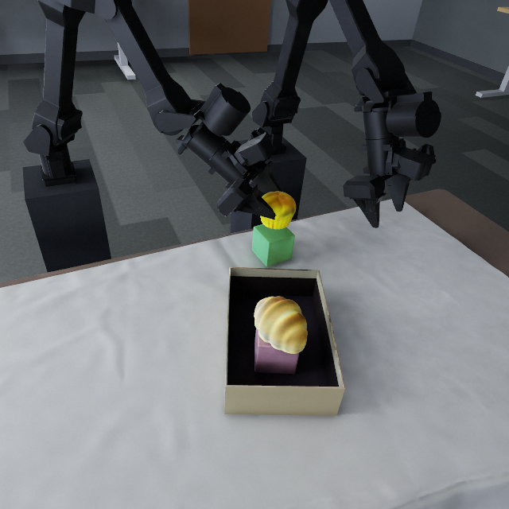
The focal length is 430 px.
Operator: What width must the gripper clear to close on the croissant at pixel (x=285, y=328)?
Robot: 0.077 m.
Operator: Along the viewing direction, how far away is the green cube at pixel (x=277, y=252)?
Robot: 0.834 m.
